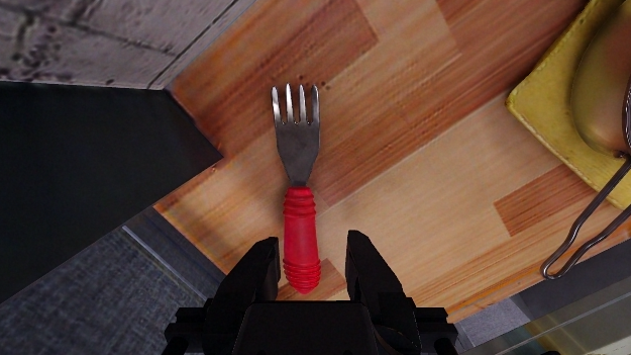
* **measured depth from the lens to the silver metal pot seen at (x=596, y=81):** 10.7 centimeters
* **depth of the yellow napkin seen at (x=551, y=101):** 12.3 centimeters
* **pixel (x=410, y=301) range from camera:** 8.8 centimeters
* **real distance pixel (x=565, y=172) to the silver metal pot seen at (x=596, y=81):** 5.9 centimeters
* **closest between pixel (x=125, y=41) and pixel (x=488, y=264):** pixel (x=125, y=41)
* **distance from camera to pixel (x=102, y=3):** 6.3 centimeters
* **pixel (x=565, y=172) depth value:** 14.2 centimeters
